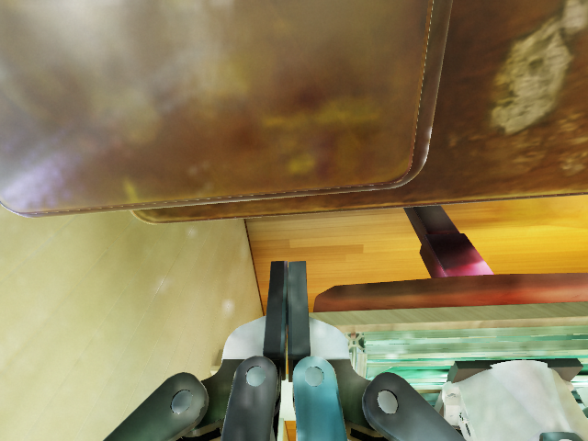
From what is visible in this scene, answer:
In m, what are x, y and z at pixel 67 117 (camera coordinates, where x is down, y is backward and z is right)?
(-0.048, -0.137, -0.105)

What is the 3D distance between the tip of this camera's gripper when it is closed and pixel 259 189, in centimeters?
5.5

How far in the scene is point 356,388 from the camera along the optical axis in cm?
8.4

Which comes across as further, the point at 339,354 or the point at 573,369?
the point at 573,369

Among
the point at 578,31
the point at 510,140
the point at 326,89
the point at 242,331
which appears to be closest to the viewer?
the point at 242,331

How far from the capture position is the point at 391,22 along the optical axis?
112mm

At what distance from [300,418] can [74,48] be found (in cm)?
15.7

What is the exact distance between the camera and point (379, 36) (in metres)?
0.115

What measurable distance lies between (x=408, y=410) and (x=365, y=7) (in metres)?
0.131

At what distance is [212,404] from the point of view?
80mm

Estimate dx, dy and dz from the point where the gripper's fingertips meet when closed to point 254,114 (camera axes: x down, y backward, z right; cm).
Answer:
(-7.1, -1.1, -1.5)

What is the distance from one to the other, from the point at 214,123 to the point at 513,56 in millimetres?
231

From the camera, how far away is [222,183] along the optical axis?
6.11 inches

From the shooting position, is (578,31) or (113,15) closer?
(113,15)

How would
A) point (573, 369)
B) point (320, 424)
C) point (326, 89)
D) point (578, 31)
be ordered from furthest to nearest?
point (573, 369) → point (578, 31) → point (326, 89) → point (320, 424)

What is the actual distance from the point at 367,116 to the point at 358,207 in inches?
6.98

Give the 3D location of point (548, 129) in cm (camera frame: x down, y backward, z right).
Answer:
(-7.8, -25.2, 21.6)

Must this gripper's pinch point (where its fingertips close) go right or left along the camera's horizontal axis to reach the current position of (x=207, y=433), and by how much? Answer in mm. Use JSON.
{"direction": "left", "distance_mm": 22}

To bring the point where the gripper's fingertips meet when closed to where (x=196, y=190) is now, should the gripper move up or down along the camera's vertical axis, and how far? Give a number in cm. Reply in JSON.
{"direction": "up", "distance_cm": 3.9}

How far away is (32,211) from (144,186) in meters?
0.072

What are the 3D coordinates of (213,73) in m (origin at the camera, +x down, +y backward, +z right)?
(-0.061, -0.125, -0.034)

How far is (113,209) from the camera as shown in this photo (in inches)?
6.73

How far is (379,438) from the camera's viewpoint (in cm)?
8.3

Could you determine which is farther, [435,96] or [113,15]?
[435,96]

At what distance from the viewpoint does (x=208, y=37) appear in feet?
0.383

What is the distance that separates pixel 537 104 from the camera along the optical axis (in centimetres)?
24.1

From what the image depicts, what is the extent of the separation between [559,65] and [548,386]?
0.408 metres
